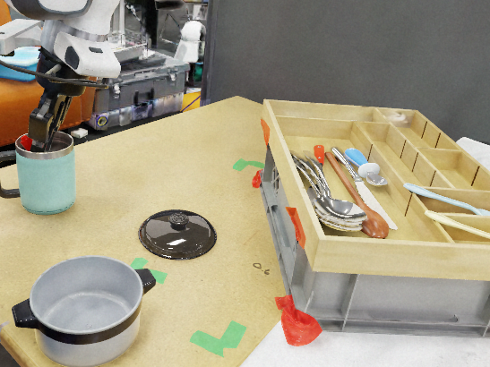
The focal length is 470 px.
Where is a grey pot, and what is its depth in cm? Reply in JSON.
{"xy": [90, 320], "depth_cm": 57.3}
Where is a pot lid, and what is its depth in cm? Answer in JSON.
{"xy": [194, 239], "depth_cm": 71.3}
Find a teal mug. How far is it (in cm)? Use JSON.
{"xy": [54, 184], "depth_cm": 74.3}
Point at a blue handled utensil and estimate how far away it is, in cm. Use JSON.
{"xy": [359, 161], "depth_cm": 72.5}
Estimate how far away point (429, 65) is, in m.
1.042
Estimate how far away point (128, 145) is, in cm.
102.5
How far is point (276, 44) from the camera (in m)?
1.288
